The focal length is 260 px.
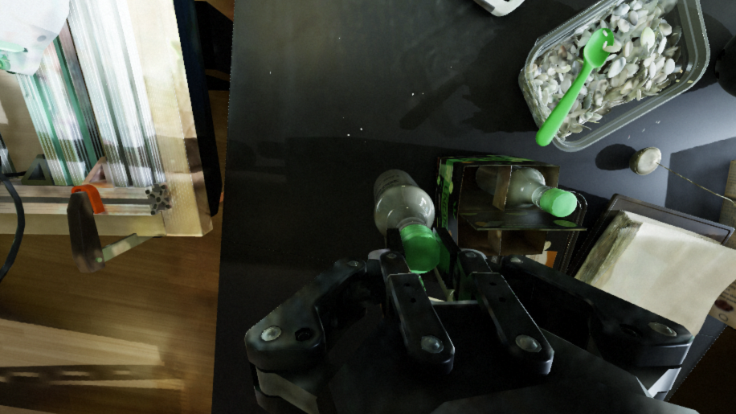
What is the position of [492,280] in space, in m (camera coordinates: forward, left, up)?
(0.096, -0.046, -0.027)

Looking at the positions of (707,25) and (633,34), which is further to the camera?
(707,25)

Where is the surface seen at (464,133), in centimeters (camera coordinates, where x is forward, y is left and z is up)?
(39.2, -14.5, 11.0)

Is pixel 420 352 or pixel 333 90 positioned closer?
pixel 420 352

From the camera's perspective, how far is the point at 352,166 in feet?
1.336

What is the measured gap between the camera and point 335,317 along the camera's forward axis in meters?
0.104

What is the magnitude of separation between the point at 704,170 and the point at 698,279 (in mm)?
173

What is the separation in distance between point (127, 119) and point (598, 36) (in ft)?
1.854

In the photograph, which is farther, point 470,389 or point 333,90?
point 333,90

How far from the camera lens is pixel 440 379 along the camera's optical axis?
65 millimetres

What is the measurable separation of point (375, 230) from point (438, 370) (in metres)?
0.375

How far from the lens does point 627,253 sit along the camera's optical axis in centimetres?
35.5

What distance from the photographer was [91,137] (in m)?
0.338

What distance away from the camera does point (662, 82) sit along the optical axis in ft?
1.064

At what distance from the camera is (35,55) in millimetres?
274

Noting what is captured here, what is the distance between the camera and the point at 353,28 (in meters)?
0.355

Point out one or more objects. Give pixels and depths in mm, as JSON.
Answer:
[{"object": "white brush", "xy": [494, 7], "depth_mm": 331}, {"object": "green utensil", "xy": [596, 52], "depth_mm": 324}, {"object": "clear food container", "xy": [697, 56], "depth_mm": 306}, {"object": "bottle", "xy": [411, 201], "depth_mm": 198}]

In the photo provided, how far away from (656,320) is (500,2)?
386 mm
